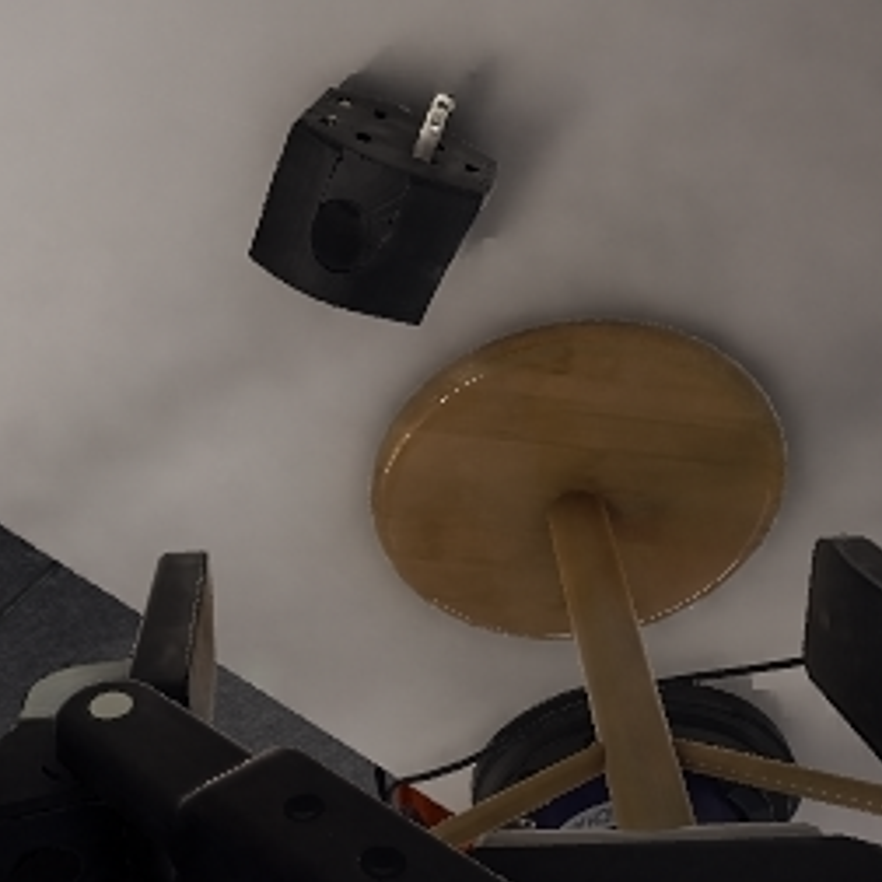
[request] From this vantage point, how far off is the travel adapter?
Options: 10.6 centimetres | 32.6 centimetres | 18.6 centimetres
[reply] 32.6 centimetres
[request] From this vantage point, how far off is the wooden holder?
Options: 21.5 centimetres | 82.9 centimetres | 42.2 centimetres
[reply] 42.2 centimetres
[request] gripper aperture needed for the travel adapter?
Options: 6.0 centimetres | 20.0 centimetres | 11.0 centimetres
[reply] 6.0 centimetres
